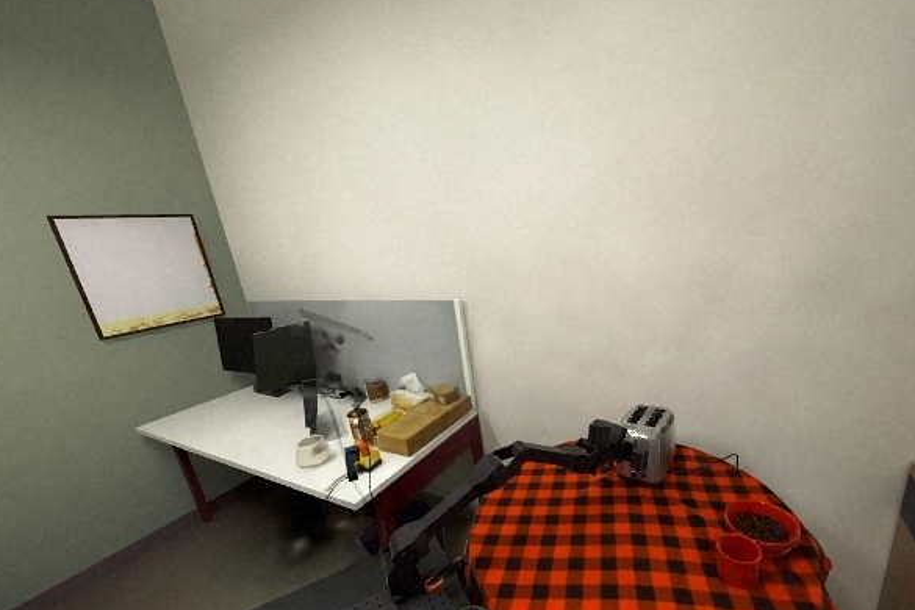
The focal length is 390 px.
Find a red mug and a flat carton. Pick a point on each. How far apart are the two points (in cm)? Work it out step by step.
Red mug: pixel (745, 568), depth ≈ 86.4 cm
Flat carton: pixel (399, 430), depth ≈ 166.7 cm
Offset across the image ≈ 101.4 cm
Depth offset = 166.7 − 86.4 = 80.3 cm
Total distance = √(offset across the image² + depth offset²) = √(101.4² + 80.3²) = 129.3 cm
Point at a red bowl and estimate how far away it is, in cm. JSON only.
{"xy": [762, 509], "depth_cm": 104.3}
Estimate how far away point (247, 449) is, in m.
1.831
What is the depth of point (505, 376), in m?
1.864
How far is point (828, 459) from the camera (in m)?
1.321
